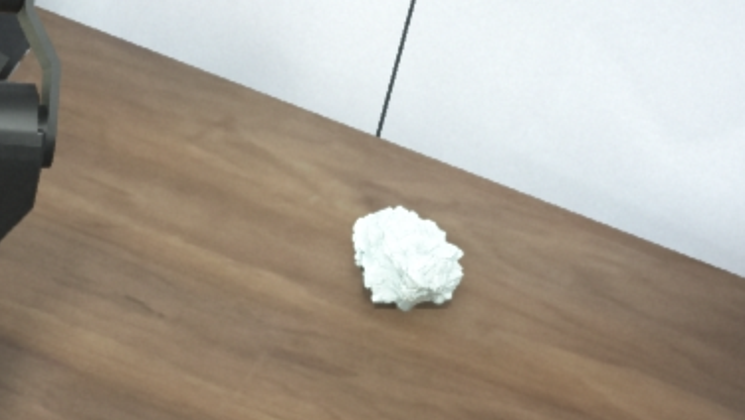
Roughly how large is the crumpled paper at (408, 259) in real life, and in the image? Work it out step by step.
True size ≈ 6.8 cm
Edges: (396, 208), (419, 302)
Apparent size = √((419 − 396)² + (302 − 208)²) = 97 px
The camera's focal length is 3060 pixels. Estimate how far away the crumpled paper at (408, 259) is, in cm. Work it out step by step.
Distance from the camera = focal length × true size ÷ apparent size = 3060 × 6.8 ÷ 97 = 214.5 cm
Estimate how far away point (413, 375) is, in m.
2.105
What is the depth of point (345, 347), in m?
2.117
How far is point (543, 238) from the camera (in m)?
2.257
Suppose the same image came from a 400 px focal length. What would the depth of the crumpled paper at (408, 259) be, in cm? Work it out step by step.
Distance from the camera = focal length × true size ÷ apparent size = 400 × 6.8 ÷ 97 = 28.0 cm
